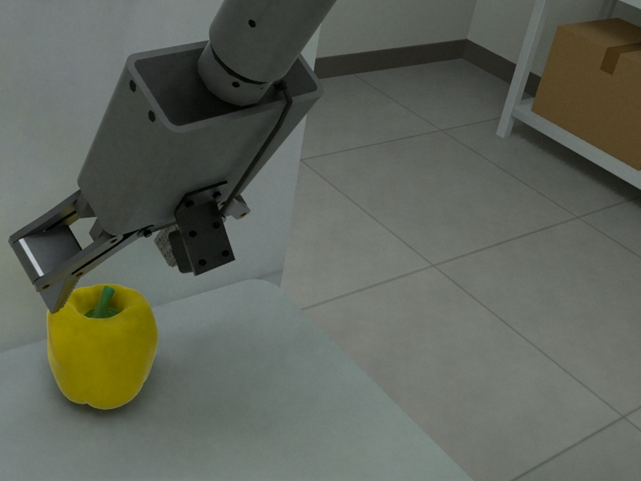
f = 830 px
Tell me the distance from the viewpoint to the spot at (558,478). I'd estimate 1.60 metres.
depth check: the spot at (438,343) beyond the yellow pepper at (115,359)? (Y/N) Y
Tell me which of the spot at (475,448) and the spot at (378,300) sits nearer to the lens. The spot at (475,448).
